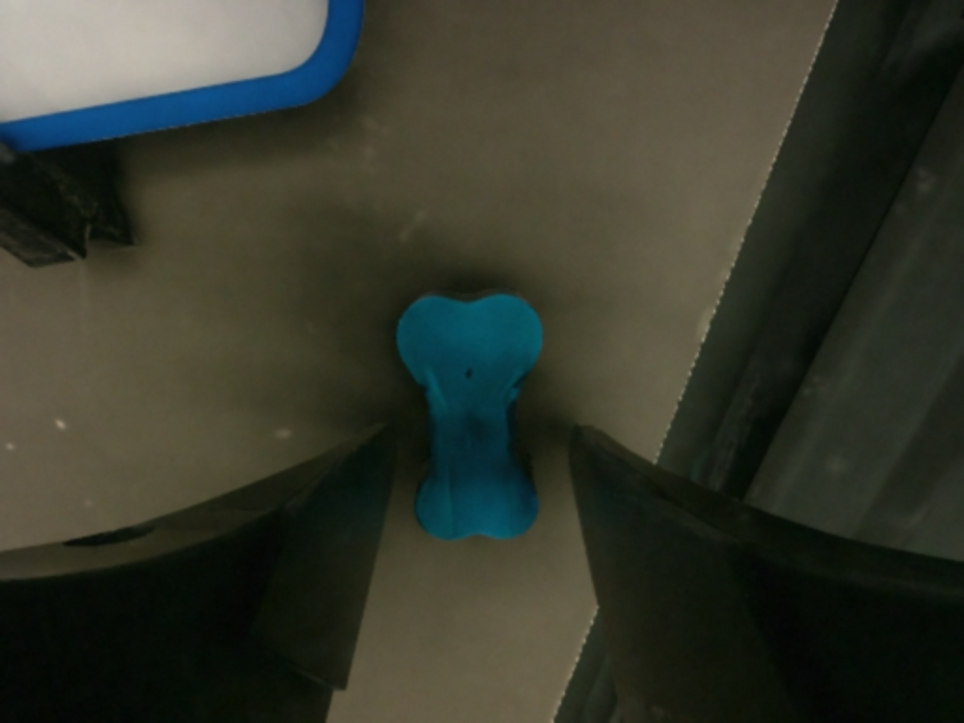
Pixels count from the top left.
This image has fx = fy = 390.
Moving straight along its axis, the tool tip reaches the level of the blue bone-shaped whiteboard eraser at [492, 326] after 0.2 inches.
Moving straight along its axis, the tool tip reaches the level of the point at [714, 304] after 1.0 inches.
Moving straight along its axis, the tool tip reaches the level of the point at [609, 80] after 2.0 inches.
Moving straight along its axis, the tool tip reaches the level of the point at [253, 38] after 0.9 inches.
To reach the point at [253, 38], the hand has to go left.
